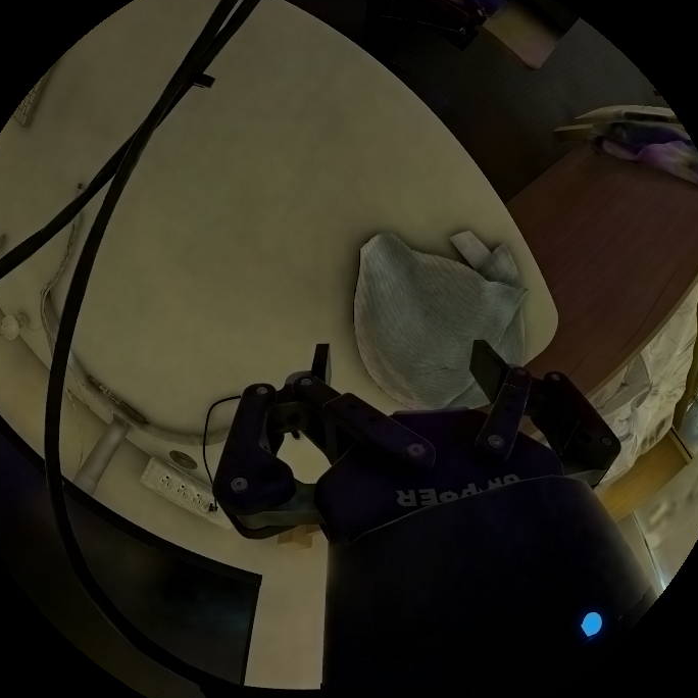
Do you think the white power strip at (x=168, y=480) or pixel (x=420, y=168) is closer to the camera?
Pixel (x=420, y=168).
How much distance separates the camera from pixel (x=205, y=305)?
28.1 centimetres.
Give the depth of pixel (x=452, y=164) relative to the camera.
20.2 centimetres.
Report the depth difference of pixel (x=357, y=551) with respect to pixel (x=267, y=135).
-14.5 centimetres.
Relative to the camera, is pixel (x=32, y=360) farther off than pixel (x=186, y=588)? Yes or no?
Yes.
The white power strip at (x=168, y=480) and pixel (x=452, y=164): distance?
67.4 centimetres.
